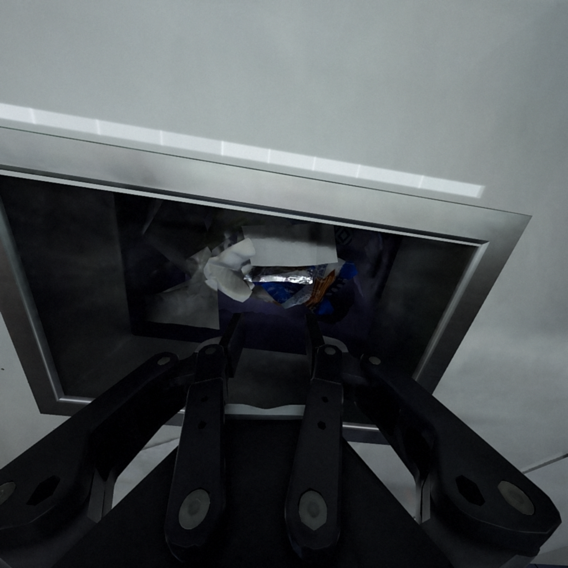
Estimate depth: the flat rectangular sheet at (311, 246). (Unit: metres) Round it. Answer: 0.25 m
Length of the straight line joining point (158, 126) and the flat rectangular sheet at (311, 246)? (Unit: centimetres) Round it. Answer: 18 cm
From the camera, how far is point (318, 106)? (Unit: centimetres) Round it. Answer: 9 cm
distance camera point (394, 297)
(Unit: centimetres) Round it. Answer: 18 cm
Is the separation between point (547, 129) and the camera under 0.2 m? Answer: yes
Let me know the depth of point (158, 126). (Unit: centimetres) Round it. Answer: 9 cm
